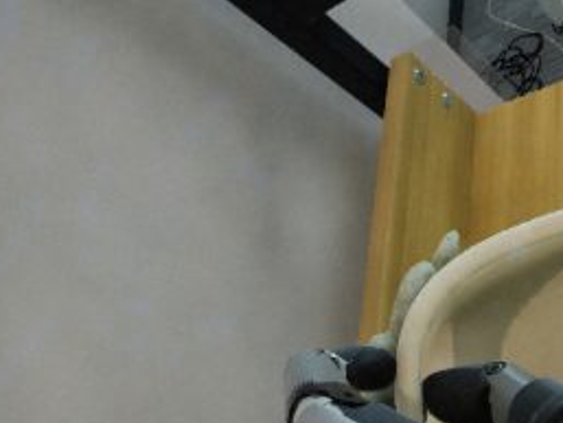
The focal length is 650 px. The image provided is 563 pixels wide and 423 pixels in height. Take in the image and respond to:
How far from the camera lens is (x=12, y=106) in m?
0.322

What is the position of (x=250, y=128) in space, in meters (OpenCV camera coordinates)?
(-0.015, -0.048, 0.410)

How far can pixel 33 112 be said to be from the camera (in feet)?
1.074

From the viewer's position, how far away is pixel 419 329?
180 millimetres

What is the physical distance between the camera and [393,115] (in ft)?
1.369

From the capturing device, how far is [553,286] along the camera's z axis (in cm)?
20.3

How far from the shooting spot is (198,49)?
1.310 ft

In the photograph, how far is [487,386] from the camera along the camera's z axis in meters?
0.161

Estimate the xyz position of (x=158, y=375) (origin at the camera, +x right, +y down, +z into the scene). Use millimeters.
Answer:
(-59, 82, 330)

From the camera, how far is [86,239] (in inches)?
12.84

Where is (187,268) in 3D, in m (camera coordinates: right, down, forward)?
(-0.047, 0.031, 0.357)

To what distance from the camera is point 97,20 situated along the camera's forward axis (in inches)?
14.24
